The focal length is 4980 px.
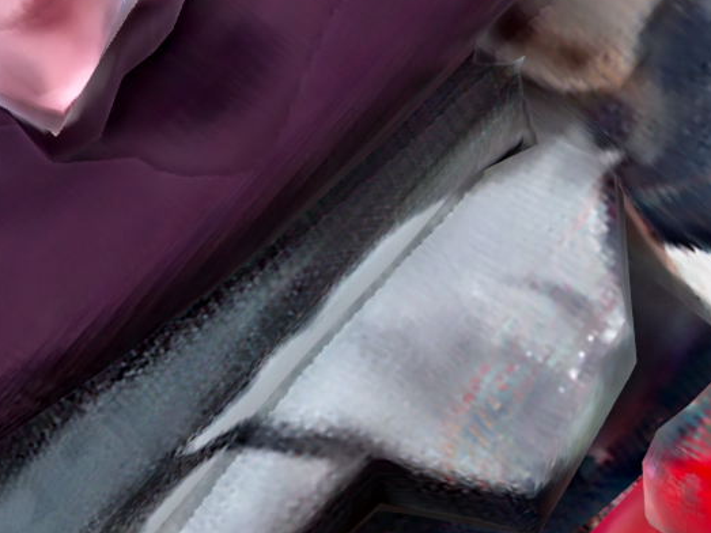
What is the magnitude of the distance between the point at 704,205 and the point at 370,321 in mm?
68

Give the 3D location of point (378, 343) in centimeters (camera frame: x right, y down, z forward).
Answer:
(0.4, 1.4, 93.8)

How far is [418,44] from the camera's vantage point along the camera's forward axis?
0.929m

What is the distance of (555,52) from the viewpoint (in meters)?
0.951

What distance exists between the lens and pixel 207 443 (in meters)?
0.922

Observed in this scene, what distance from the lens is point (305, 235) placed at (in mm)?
936

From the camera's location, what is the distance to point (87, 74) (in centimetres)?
87.1

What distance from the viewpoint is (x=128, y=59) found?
92.0cm

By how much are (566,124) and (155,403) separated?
0.100m

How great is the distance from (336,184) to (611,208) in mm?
55

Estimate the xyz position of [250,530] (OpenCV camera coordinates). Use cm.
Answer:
(-1.9, 4.9, 92.7)

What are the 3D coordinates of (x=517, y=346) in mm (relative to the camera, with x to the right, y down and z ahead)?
(31, 15, 942)

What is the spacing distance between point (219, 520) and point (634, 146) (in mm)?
108

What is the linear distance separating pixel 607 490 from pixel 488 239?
0.057 meters

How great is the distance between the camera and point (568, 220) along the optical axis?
37.55 inches

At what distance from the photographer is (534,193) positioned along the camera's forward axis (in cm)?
95.5

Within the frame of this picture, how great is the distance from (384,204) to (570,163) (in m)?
0.043

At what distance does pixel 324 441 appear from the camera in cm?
93.0
